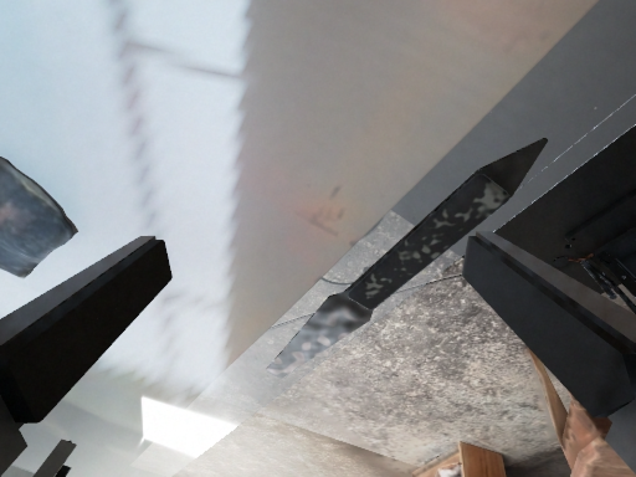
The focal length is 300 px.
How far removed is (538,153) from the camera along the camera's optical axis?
0.105 metres

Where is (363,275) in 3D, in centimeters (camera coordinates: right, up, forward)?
(2.3, -1.8, 15.0)

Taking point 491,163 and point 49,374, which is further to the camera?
point 491,163

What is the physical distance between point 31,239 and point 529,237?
0.787 m

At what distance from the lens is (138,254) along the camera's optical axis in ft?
0.237

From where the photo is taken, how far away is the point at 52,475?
0.244 m

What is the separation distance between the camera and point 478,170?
11.2 cm

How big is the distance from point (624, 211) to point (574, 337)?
2.487ft

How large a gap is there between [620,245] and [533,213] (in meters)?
0.154

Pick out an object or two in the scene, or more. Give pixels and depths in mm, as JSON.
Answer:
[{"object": "dark pointed knife", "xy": [482, 199], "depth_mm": 115}]

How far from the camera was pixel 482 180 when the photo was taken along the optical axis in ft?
0.363

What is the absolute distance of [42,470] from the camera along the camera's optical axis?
24.3 cm

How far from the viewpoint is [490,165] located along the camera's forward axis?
110 millimetres

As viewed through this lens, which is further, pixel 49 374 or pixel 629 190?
pixel 629 190

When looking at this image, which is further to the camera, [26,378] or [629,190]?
[629,190]

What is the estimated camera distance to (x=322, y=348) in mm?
191

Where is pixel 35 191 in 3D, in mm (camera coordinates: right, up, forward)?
(-145, 24, 154)

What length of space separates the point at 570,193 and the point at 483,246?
68.5 centimetres
